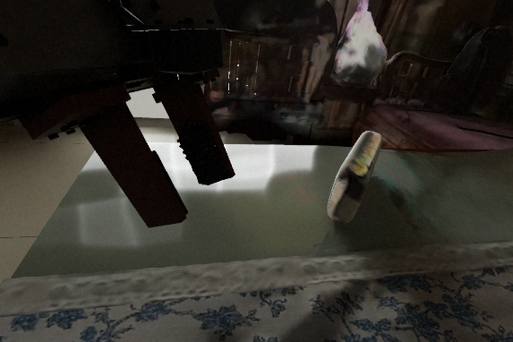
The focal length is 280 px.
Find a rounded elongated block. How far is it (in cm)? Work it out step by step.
Pixel: (356, 182)
Opposite edges: (339, 170), (368, 181)
Apparent span = √((368 - 339)² + (181 - 170)²) = 31 px
Physical span ≈ 3.9 cm
Depth = focal length × physical span / apparent span = 280 × 3.9 / 31 = 35.2 cm
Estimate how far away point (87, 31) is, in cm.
10.6
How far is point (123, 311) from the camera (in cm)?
23.2
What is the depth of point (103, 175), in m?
0.406
